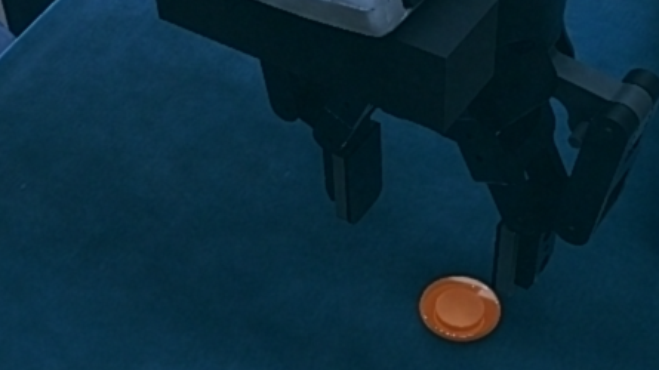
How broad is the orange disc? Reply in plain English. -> About 1.2 inches.
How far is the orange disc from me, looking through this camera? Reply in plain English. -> I'd estimate 19.7 inches.
